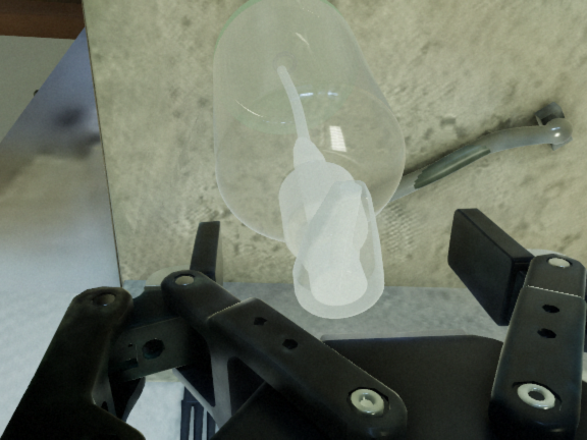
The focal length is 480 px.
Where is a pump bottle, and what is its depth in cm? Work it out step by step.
Location: (301, 164)
Edge pixels: (215, 159), (405, 159)
Span in pixels = 405 - 215 = 190 px
Real span ≈ 6.9 cm
Depth = focal length · real span / span in pixels = 480 · 6.9 / 190 = 17.4 cm
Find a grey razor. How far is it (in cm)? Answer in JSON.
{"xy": [554, 134], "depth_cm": 27.1}
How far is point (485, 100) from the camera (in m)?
0.288
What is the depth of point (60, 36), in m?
1.014
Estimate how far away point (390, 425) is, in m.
0.069
